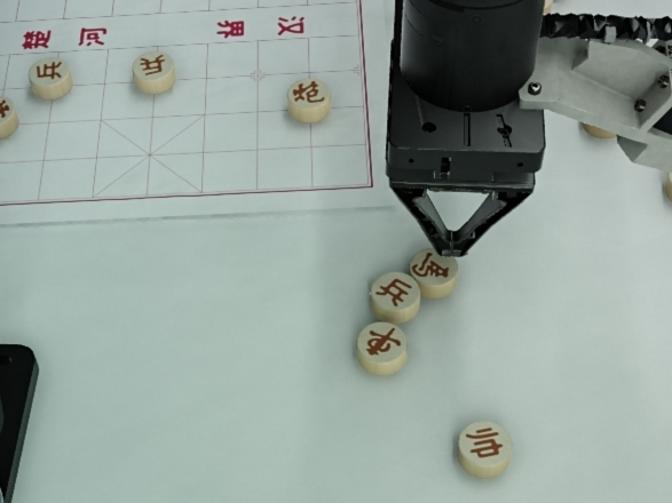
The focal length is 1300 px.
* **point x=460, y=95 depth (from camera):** 54 cm
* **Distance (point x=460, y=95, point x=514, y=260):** 16 cm
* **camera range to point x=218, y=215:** 71 cm
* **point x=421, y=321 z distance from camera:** 66 cm
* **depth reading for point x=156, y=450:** 62 cm
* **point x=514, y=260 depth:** 68 cm
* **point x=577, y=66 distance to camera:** 56 cm
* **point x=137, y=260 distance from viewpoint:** 69 cm
